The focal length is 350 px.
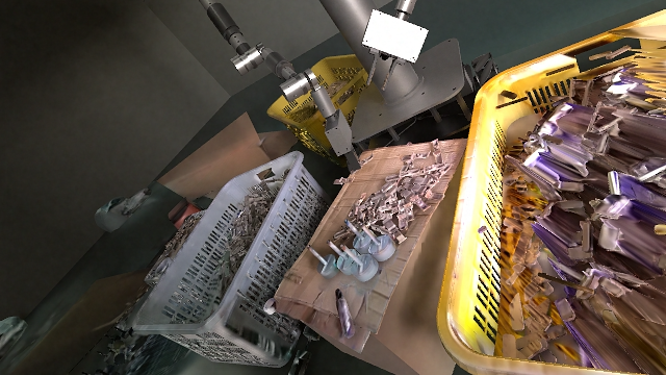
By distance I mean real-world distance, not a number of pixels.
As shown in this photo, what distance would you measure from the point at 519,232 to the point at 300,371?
0.790 meters

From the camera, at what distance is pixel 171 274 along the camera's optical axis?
1501 mm

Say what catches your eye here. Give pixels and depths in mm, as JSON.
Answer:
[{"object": "plastic crate", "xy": [253, 245], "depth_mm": 1180}, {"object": "disc fitting", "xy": [363, 265], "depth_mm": 787}]

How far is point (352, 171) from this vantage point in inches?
44.54

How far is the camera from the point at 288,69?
102.7 centimetres

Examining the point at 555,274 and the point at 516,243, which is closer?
the point at 555,274

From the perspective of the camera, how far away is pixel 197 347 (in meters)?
1.365

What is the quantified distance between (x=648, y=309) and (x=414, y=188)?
0.482 meters

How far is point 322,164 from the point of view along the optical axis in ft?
7.111

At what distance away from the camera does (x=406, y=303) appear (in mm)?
764

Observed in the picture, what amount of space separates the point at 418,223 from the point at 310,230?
71.1 cm

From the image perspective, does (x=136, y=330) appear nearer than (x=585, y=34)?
Yes

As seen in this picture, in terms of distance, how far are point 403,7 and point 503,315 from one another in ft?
2.424

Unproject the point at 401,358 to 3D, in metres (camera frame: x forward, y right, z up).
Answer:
(0.748, 0.145, -0.364)

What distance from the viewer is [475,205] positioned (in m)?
0.758

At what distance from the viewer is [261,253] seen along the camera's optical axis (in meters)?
1.226

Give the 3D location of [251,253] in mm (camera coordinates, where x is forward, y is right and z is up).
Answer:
(1159, -270, -218)

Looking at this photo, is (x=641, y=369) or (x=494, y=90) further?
(x=494, y=90)
